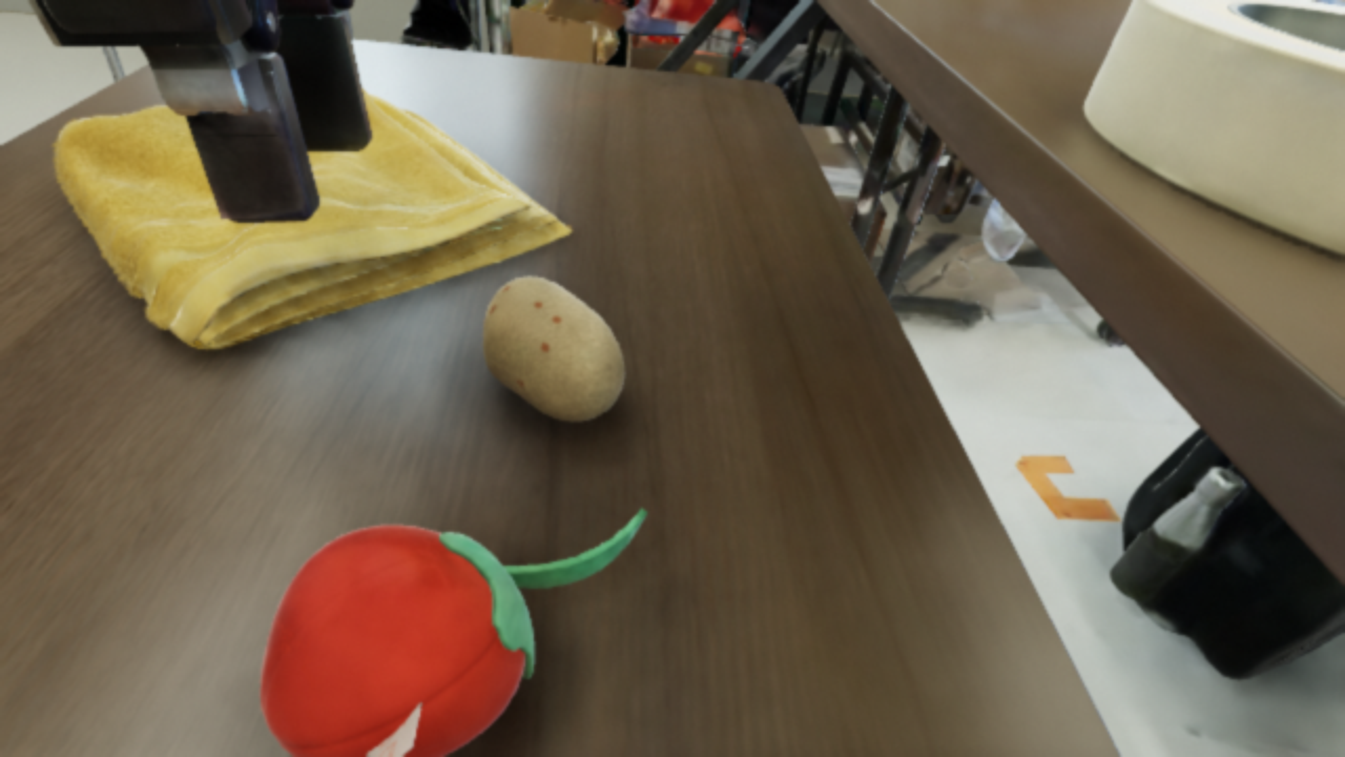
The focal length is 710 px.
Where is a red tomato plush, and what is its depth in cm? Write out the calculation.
Location: (457, 615)
Opposite edges: (449, 532), (462, 746)
Span in the image = √((462 − 449)² + (746 − 532)²) = 214 px
Actual span ≈ 4.3 cm
Distance from the camera = focal length × actual span / span in the image = 710 × 4.3 / 214 = 14.3 cm
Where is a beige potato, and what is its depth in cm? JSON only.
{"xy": [547, 360], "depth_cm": 23.3}
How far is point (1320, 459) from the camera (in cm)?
8.2
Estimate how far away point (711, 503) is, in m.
0.229
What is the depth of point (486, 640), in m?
0.143
